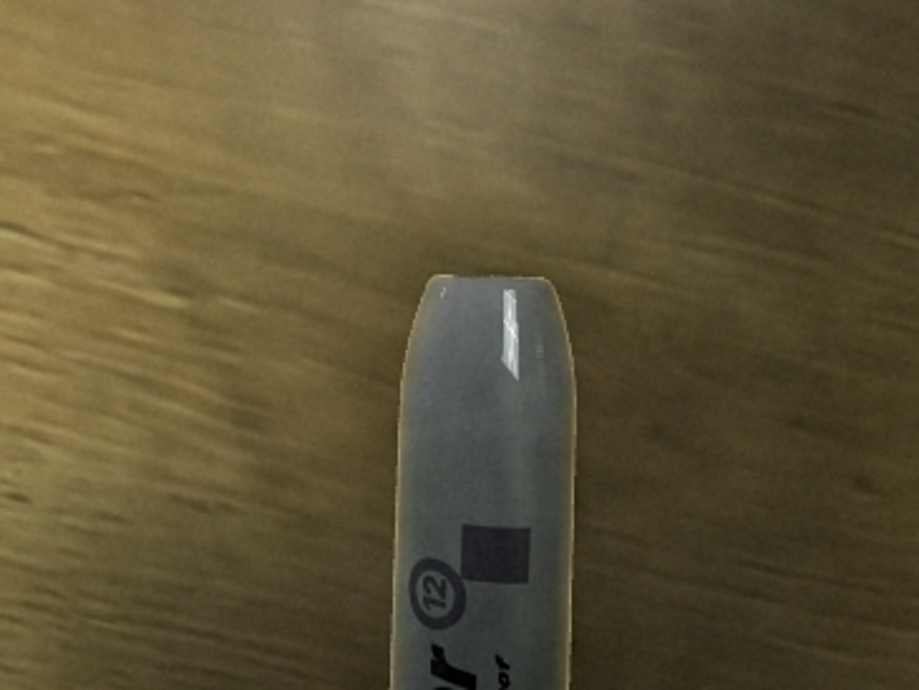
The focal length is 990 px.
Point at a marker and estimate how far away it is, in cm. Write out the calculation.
Location: (497, 588)
Opposite edges: (393, 621), (571, 627)
Apparent size = √((571 − 393)² + (627 − 621)²) = 178 px
True size ≈ 1.9 cm
Depth = focal length × true size ÷ apparent size = 990 × 1.9 ÷ 178 = 10.6 cm
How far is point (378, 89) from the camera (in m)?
0.156
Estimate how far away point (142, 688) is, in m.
0.173
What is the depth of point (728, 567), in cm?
16.7
